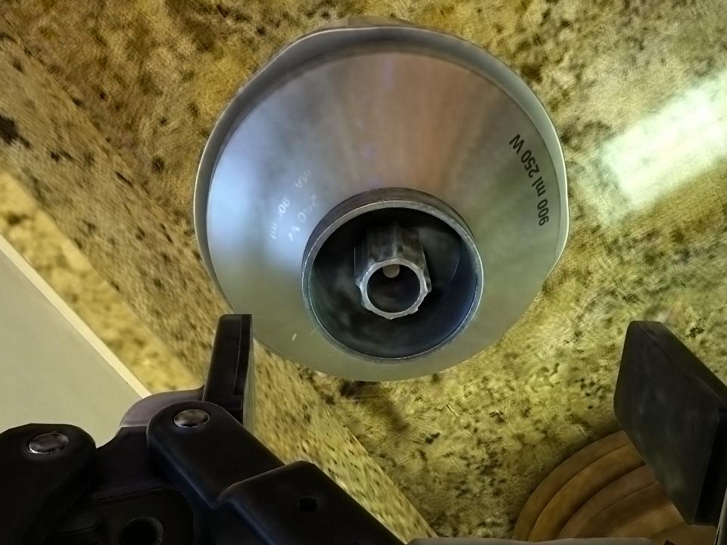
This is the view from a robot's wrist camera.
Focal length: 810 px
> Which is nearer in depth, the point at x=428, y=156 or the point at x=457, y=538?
the point at x=457, y=538
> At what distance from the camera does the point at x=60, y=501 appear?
about 9.8 cm
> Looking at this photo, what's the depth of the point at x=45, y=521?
about 9.5 cm
